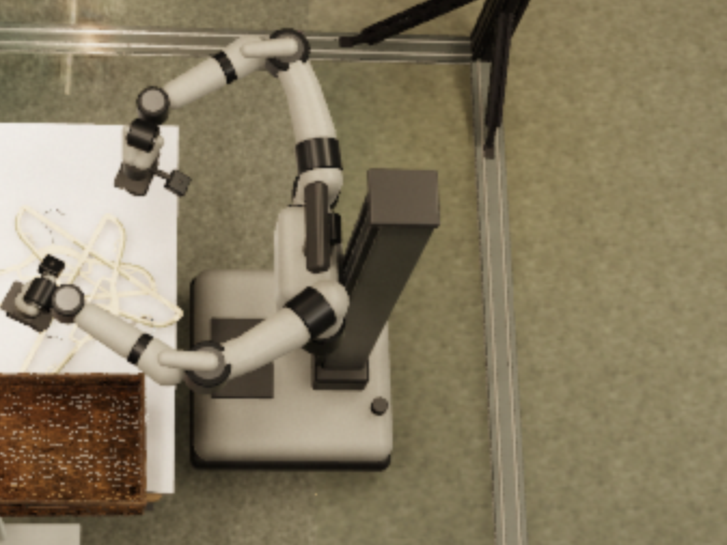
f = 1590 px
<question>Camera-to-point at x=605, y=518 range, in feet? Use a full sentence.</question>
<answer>Along the camera's viewing axis, the point at x=605, y=518 is 13.1 ft out.</answer>
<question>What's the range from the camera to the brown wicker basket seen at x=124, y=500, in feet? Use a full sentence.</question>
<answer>The camera depth at the brown wicker basket seen at x=124, y=500 is 10.1 ft.</answer>
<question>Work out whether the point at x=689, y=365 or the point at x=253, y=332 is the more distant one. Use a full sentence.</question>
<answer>Of the two, the point at x=689, y=365 and the point at x=253, y=332, the farther is the point at x=689, y=365.</answer>
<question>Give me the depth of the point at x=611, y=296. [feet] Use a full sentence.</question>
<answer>From the look of it, the point at x=611, y=296 is 13.8 ft from the camera.</answer>
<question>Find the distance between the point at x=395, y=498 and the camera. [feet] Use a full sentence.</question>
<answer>From the viewpoint of this photo, the point at x=395, y=498 is 12.9 ft away.</answer>
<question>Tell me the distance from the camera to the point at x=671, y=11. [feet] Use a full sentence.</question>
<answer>Seen from the camera, the point at x=671, y=11 lies at a depth of 14.9 ft.</answer>
